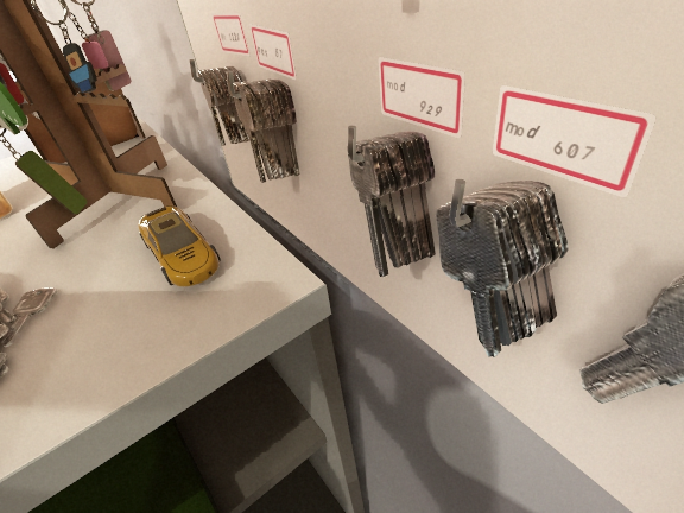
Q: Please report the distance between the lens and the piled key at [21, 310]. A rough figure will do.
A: 26 centimetres.
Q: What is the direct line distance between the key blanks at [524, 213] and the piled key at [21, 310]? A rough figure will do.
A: 30 centimetres.
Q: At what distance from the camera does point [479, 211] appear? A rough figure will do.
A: 10 centimetres.
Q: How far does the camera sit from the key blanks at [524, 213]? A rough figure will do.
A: 10 centimetres.
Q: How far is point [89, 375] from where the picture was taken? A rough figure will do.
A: 22 centimetres.
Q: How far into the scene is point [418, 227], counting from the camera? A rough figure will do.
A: 15 centimetres.
